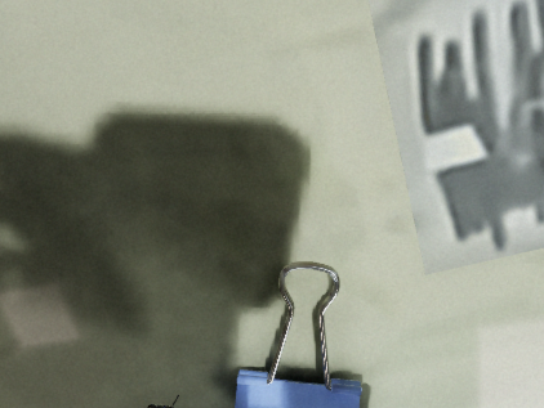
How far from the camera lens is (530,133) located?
9.1 cm

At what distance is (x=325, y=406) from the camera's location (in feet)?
0.343

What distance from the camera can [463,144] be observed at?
3.68 inches

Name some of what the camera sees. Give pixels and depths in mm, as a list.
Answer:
- blue clip (266,398): 106 mm

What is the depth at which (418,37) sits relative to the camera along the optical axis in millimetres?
90

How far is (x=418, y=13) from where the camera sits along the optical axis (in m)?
0.089

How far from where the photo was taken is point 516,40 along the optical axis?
0.088 meters

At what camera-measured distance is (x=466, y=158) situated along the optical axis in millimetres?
94

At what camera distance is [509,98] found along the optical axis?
9.0 cm
